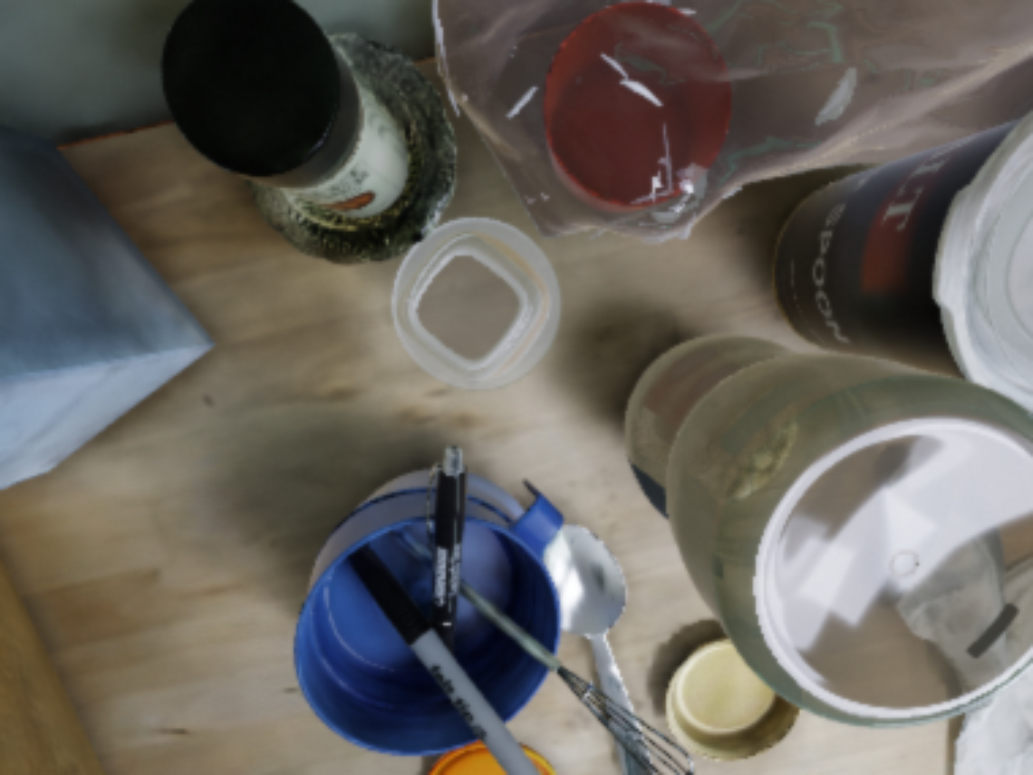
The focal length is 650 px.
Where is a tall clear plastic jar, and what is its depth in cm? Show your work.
Location: (947, 496)
Endpoints: (818, 717), (879, 359)
Span in the image = √((879 − 818)² + (717 − 359)²) = 363 px
Real span ≈ 8.0 cm
Depth = focal length × real span ÷ span in the image = 650 × 8.0 ÷ 363 = 14.3 cm
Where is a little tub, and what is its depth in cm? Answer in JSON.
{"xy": [474, 295], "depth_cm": 24.9}
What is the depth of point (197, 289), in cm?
30.7
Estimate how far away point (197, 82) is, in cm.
17.9
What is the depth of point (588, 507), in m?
0.335
